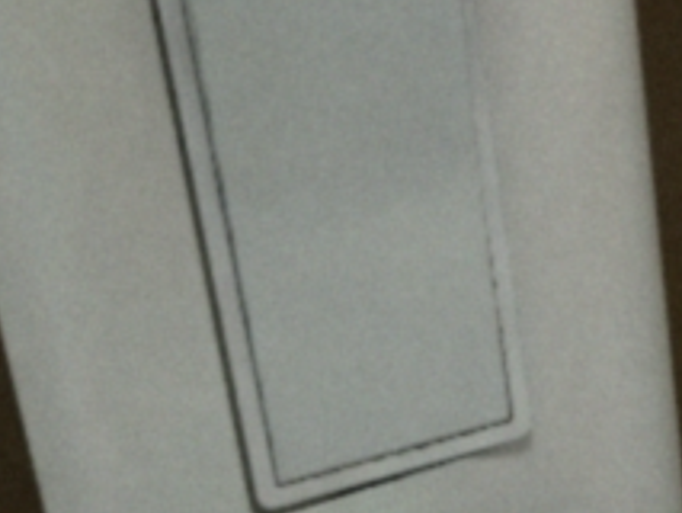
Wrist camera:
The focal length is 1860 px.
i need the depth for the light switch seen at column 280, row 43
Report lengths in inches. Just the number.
7.3

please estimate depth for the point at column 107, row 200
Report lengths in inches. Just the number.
7.4

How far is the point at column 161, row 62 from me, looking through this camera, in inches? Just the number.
7.3

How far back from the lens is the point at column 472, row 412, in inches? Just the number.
8.2

